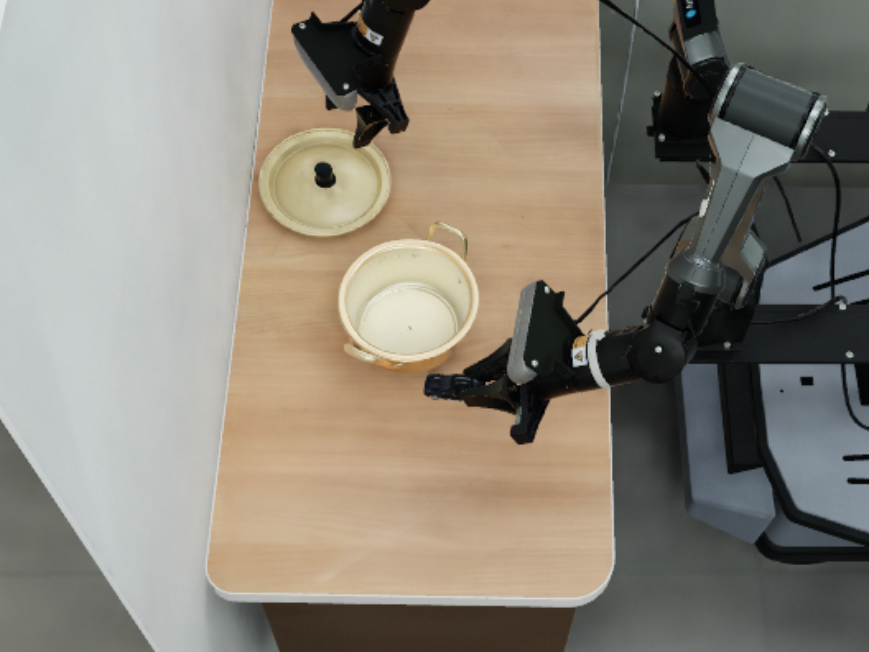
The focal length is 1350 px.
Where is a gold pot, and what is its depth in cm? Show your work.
Position in the image: (402, 318)
Opposite edges: (339, 317), (477, 286)
Size in the image = √((477 − 339)² + (317 − 286)²) = 141 px
True size ≈ 16.5 cm
Distance = focal length × true size / size in the image = 1350 × 16.5 / 141 = 158.0 cm
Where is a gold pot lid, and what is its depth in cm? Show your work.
Position in the image: (302, 196)
Opposite edges: (258, 182), (391, 182)
Size in the image = 391 − 258 = 133 px
True size ≈ 16.7 cm
Distance = focal length × true size / size in the image = 1350 × 16.7 / 133 = 169.5 cm
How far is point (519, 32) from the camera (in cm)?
183.4
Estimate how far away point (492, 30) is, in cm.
183.4
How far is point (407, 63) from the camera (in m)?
1.806
